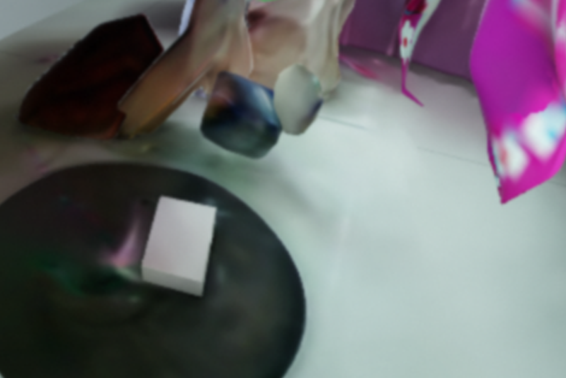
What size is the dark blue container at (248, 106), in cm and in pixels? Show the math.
Real size ≈ 9.7 cm
Edges: (207, 102), (282, 130)
Apparent size = √((282 − 207)² + (130 − 102)²) = 80 px
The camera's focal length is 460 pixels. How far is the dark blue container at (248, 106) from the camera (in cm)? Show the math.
Distance from the camera = focal length × real size / apparent size = 460 × 9.7 / 80 = 55.8 cm
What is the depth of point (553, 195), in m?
0.667
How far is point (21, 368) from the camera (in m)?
0.316
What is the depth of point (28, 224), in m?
0.450
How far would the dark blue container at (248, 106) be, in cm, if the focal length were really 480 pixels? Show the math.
Distance from the camera = focal length × real size / apparent size = 480 × 9.7 / 80 = 58.2 cm
